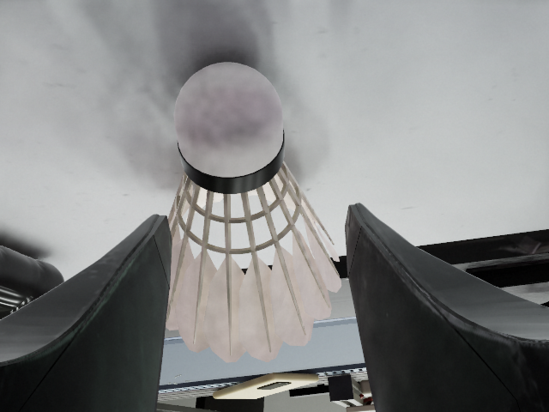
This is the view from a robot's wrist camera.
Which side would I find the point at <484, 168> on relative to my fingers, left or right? right
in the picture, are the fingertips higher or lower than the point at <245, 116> lower
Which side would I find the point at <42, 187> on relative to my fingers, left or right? left
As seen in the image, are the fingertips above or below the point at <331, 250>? above
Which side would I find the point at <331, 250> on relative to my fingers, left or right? right
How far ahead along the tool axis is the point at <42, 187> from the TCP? 39 mm
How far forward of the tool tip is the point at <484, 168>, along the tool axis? 45 mm
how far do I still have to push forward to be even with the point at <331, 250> 17 mm
